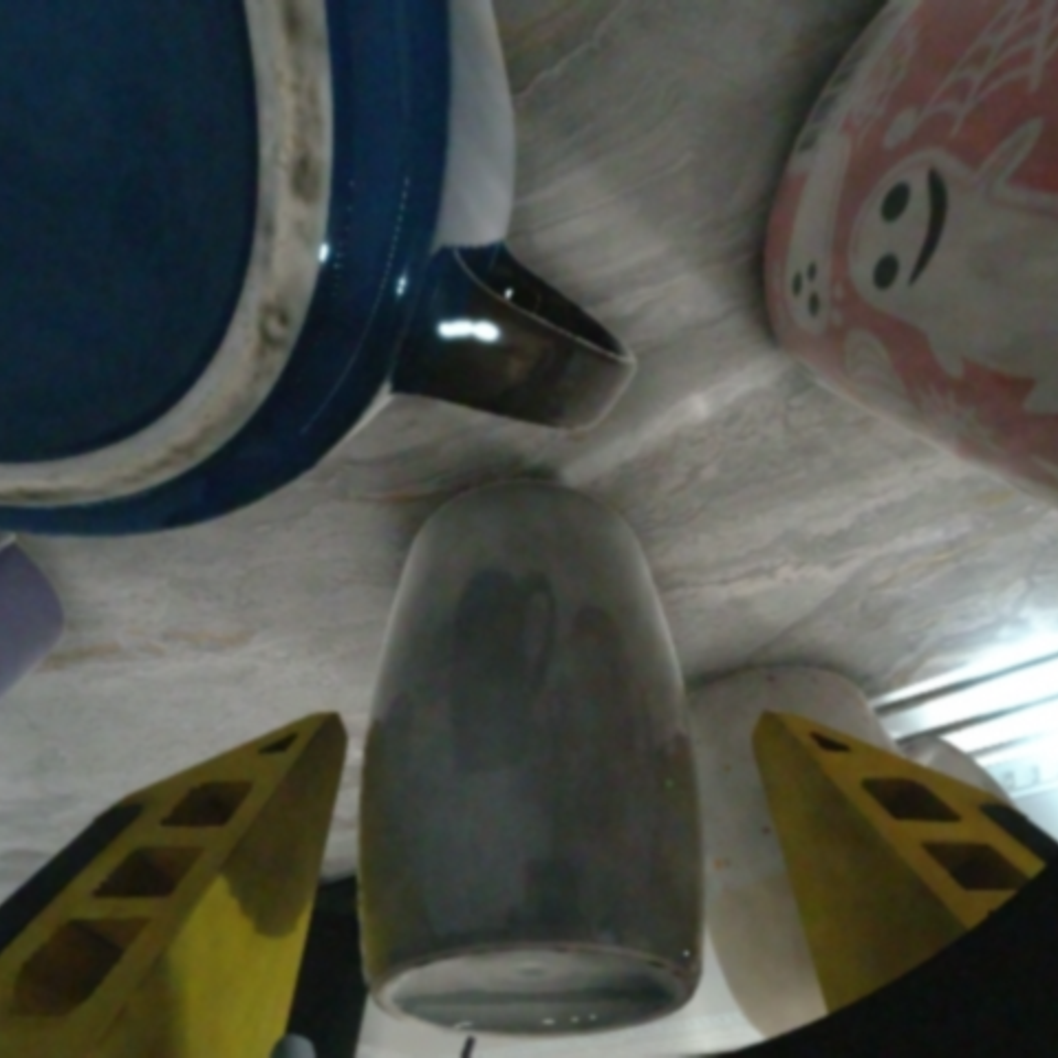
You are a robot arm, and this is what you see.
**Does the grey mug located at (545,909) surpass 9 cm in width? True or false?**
False

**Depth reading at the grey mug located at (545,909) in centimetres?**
6.1

